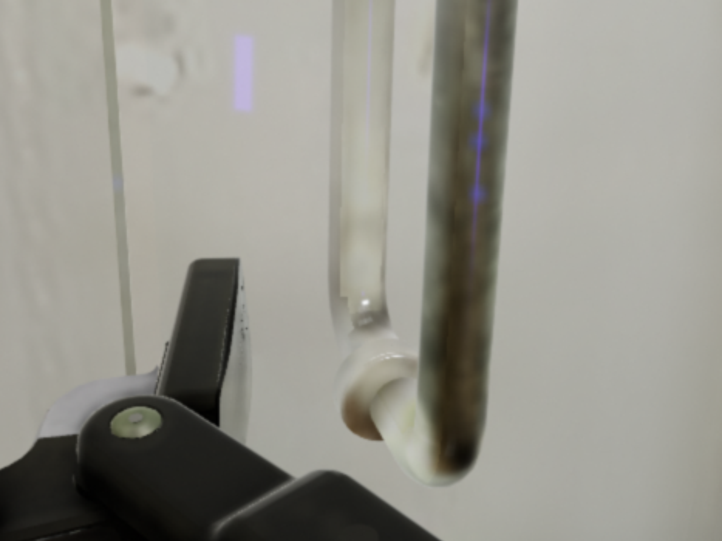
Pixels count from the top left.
From the camera, how far is the point at 475,14? (in m)
Answer: about 0.279 m
Depth order question: does the point at 495,217 come after the point at 271,470 going away from the camera?
Answer: yes
distance camera the point at 483,257
(in m)
Answer: about 0.310 m
Let me know the depth of the point at 235,294. (in m)
Answer: about 0.143 m
How far is the point at 130,98 from where the picture was taken? (in m)
Answer: about 1.194 m
Compute the depth of the point at 444,345 in camera coordinates. (in m)
Answer: about 0.321 m
If I drew a straight line from the point at 235,294 to the point at 130,98, how long would it be? (in m)
Answer: about 1.088 m
